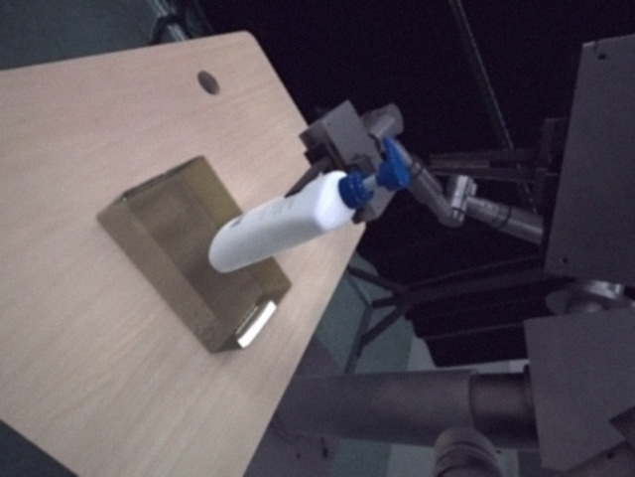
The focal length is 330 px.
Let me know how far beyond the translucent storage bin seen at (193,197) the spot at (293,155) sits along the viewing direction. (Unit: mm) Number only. 346
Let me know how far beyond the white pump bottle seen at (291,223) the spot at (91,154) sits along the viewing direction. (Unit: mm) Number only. 99
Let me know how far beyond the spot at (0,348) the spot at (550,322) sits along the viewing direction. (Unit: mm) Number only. 333
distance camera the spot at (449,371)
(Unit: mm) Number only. 723
